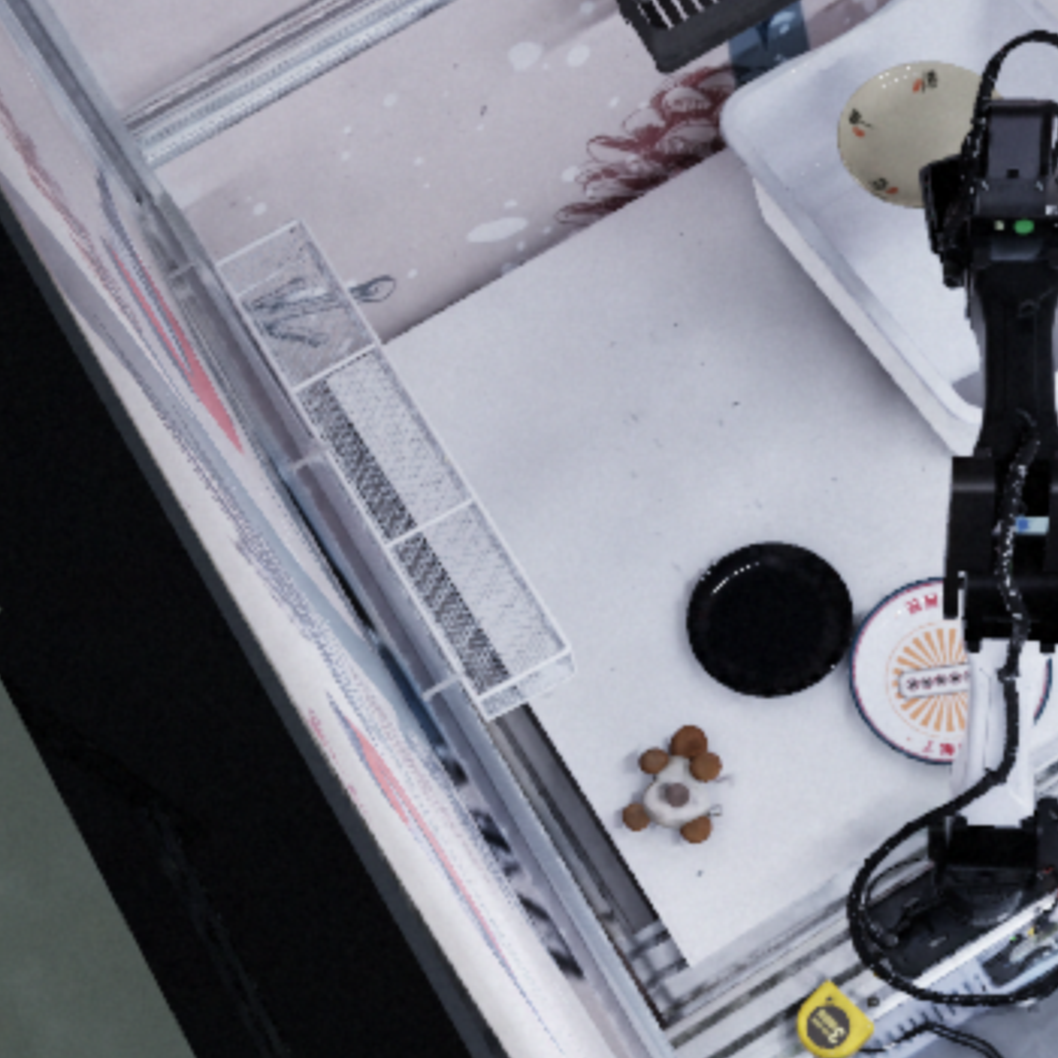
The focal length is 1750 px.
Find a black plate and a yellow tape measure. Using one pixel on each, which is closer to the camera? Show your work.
Black plate: at (754, 603), depth ≈ 160.3 cm
Yellow tape measure: at (844, 1026), depth ≈ 144.4 cm
Comparison: 144.4 < 160.3
Closer to the camera: yellow tape measure
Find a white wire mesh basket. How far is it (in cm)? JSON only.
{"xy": [557, 675], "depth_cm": 125.1}
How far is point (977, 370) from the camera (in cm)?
165.5
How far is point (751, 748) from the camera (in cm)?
156.3
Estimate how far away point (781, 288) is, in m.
1.711
